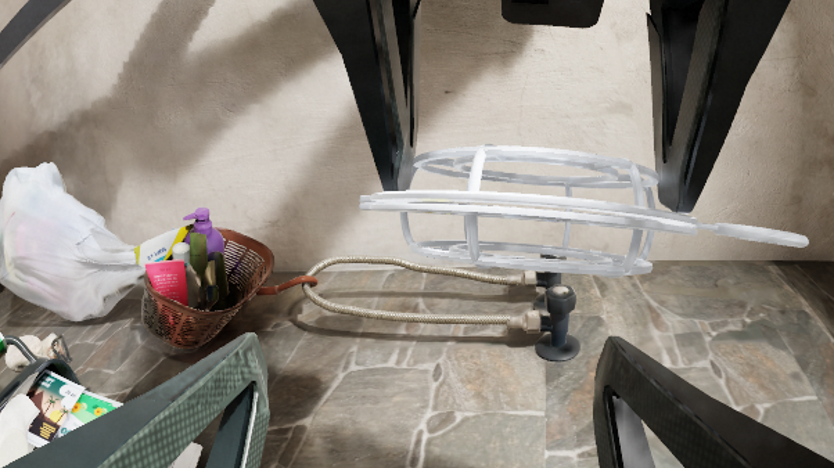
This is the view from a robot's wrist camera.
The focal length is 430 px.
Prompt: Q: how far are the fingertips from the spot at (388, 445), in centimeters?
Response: 29.7

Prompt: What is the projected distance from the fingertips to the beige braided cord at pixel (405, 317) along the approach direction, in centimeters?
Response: 29.2

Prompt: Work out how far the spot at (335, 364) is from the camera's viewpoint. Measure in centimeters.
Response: 47.9

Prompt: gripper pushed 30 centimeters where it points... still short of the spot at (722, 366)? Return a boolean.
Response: false

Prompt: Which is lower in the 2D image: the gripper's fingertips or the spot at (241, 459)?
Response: the spot at (241, 459)

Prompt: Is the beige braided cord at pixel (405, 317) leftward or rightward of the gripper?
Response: left

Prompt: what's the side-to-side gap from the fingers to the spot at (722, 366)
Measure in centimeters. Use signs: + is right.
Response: 31.0

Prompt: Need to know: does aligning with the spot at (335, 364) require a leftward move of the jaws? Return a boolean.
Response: true

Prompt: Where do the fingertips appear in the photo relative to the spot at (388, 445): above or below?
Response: above

